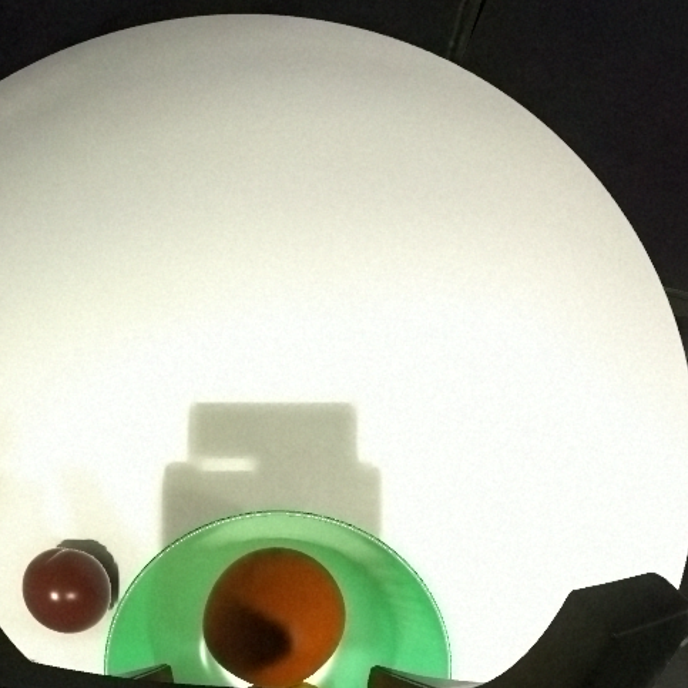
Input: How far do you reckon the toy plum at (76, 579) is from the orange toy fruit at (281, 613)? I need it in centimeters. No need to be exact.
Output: 11
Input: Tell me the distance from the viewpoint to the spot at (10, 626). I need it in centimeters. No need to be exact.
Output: 19
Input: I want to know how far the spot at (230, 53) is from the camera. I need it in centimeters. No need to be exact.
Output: 46
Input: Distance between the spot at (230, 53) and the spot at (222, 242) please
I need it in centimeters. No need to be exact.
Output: 32
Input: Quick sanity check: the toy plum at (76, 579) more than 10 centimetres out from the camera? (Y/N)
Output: Y
